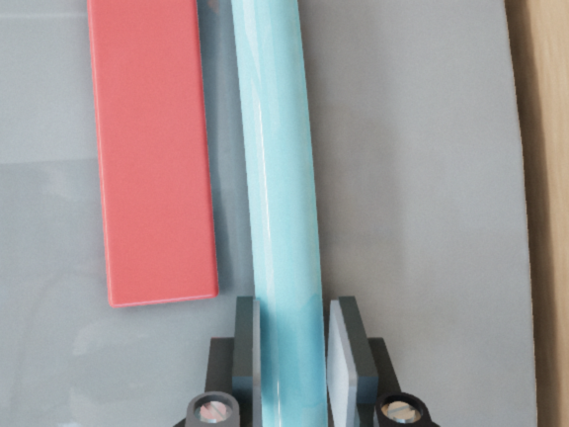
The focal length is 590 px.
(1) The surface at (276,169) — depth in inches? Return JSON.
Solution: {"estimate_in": 6.8}
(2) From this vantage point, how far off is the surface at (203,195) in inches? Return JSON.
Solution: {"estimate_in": 7.3}
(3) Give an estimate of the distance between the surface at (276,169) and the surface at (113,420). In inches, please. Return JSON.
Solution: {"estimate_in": 3.6}
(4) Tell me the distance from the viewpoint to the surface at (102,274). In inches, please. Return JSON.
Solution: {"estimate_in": 7.1}
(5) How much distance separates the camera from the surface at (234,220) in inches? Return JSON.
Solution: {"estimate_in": 7.5}
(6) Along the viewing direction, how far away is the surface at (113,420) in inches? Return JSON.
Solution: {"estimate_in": 7.1}
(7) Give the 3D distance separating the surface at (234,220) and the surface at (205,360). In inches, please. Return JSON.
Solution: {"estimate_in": 1.8}
